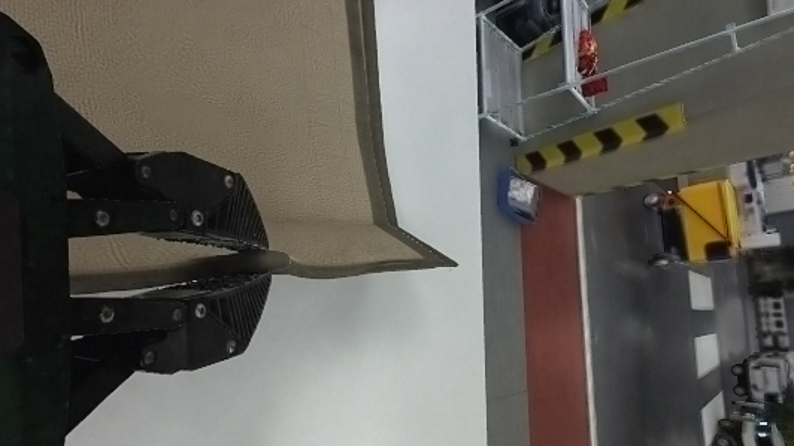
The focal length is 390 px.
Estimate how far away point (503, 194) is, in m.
2.030
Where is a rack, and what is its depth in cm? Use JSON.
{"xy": [488, 103], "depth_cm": 193.5}
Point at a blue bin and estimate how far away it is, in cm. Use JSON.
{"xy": [505, 199], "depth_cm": 201.3}
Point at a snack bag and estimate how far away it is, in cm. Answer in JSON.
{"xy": [581, 66], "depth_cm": 175.9}
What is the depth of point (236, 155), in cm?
28.6
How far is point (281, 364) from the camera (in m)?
0.306
